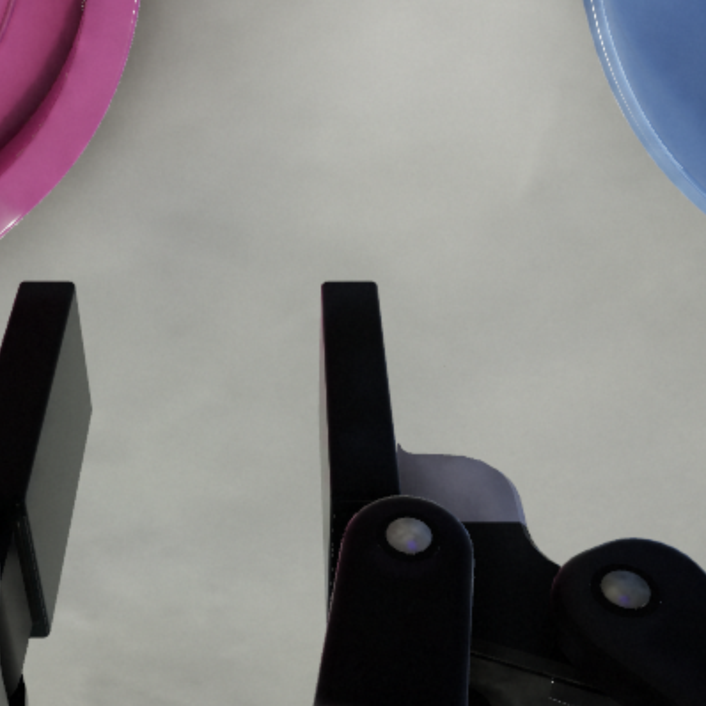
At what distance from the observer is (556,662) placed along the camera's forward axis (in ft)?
0.341

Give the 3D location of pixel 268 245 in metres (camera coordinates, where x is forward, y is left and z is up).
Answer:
(0.270, 0.020, 0.025)

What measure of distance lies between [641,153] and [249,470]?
0.133 m

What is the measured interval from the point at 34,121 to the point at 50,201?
0.027m

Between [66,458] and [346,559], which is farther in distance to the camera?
[66,458]

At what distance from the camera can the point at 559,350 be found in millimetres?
293

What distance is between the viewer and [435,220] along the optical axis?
0.876 ft

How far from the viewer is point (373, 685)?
0.308 ft

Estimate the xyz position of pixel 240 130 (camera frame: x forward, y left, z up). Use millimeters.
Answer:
(250, 25, 49)

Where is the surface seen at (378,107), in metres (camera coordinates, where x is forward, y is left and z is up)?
(0.248, -0.006, 0.053)

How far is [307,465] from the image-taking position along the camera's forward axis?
12.46 inches

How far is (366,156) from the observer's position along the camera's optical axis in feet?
0.838

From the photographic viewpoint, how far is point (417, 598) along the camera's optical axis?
0.100 metres

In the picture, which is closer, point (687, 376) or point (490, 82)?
point (490, 82)

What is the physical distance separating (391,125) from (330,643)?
0.170m

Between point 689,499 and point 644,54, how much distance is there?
17.0 centimetres

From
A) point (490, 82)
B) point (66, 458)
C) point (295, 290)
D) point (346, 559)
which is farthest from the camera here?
point (295, 290)

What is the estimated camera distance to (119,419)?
30.3 centimetres

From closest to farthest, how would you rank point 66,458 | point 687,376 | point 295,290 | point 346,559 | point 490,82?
point 346,559, point 66,458, point 490,82, point 295,290, point 687,376

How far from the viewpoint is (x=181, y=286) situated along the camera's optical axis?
0.907 ft

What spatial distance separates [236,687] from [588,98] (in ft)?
0.743

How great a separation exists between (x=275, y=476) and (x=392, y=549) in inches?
8.52

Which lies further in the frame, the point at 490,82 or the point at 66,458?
the point at 490,82
